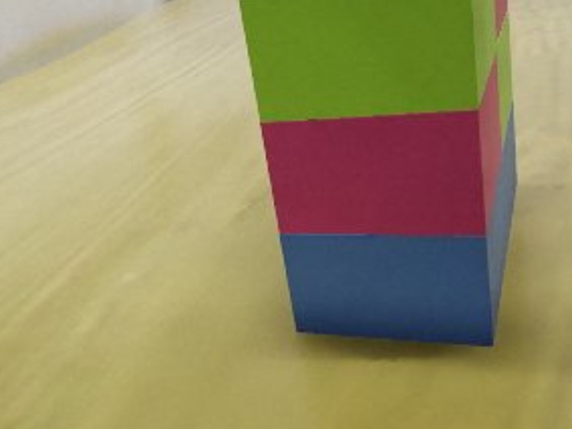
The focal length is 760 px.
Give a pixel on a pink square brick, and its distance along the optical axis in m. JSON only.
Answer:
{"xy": [432, 178], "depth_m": 0.113}

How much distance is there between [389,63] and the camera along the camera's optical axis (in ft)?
0.352

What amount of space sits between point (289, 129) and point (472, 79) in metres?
0.027

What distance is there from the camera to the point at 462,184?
0.112m

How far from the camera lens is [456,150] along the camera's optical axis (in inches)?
4.33

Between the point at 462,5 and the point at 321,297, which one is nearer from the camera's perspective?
the point at 462,5

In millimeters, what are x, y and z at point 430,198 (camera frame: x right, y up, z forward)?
(21, 2, 114)

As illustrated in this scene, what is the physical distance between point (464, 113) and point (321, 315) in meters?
0.042

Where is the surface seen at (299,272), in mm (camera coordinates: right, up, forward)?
(2, -10, 127)

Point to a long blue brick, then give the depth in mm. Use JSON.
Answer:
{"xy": [460, 280], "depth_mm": 119}

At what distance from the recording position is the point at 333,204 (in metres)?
0.120

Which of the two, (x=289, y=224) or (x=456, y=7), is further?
(x=289, y=224)

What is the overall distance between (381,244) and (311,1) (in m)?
0.039

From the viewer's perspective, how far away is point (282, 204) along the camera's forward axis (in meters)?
0.123

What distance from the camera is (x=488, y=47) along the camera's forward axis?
4.73 inches

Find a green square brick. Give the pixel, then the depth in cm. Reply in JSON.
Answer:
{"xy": [413, 9], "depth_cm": 10.3}

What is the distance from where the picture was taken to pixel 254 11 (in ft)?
0.359

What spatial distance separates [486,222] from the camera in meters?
0.115
